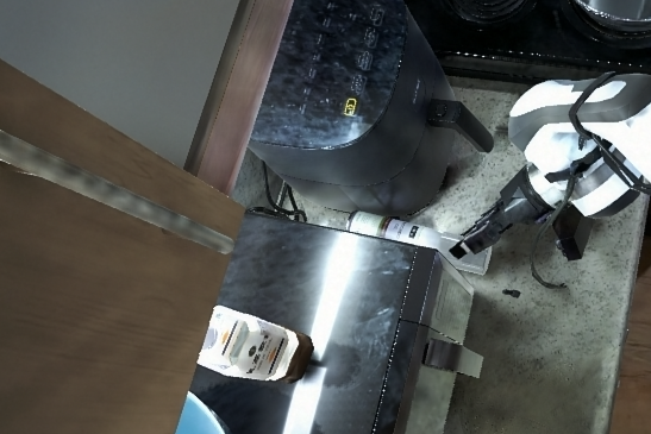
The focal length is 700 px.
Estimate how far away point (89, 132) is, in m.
0.38
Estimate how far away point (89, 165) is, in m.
0.38
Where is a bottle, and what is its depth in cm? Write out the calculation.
Pixel: (251, 343)
Edge pixels: (249, 377), (266, 321)
Apparent size = sqrt((266 - 249)^2 + (377 - 321)^2) = 59 px
Physical size ≈ 5.8 cm
Depth = focal length * physical size / apparent size = 700 * 5.8 / 59 = 68.8 cm
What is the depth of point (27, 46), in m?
0.55
